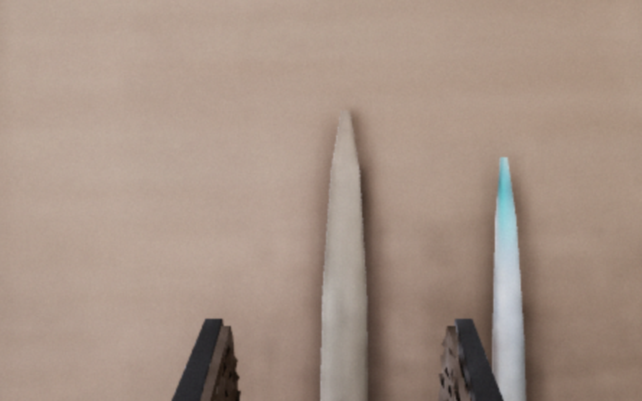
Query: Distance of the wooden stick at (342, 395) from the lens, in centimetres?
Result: 17.6 centimetres, roughly.
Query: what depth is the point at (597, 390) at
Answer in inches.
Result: It's roughly 7.1 inches from the lens.
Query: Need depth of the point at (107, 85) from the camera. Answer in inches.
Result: Estimated at 7.2 inches.
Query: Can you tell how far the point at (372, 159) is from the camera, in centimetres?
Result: 18.1 centimetres from the camera.
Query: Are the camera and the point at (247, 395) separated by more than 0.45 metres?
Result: no
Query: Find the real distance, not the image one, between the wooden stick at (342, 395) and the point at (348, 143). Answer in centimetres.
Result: Just about 7.7 centimetres.
